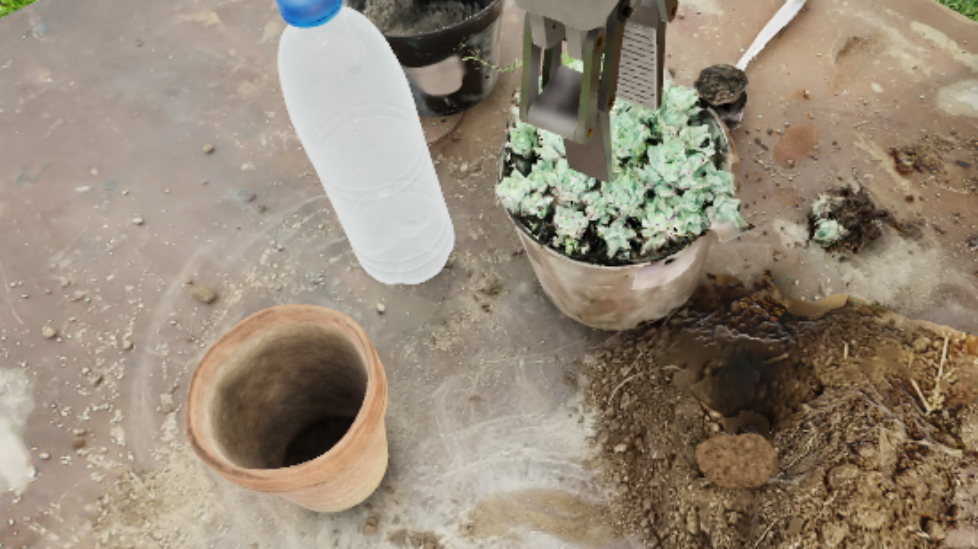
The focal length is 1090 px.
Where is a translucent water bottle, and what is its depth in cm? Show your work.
Pixel: (409, 235)
Endpoints: (315, 167), (422, 131)
Span in pixels = √((422 - 315)² + (167 - 131)²) = 113 px
Physical span ≈ 6.6 cm
Distance = focal length · physical span / span in pixels = 1090 · 6.6 / 113 = 63.7 cm
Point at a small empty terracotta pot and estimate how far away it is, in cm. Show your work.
Pixel: (274, 404)
Endpoints: (185, 407), (385, 407)
Span in pixels = 385 - 185 = 200 px
Physical span ≈ 11.0 cm
Distance = focal length · physical span / span in pixels = 1090 · 11.0 / 200 = 60.0 cm
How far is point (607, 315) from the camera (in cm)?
69.0
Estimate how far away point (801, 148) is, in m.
0.78
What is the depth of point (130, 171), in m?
0.82
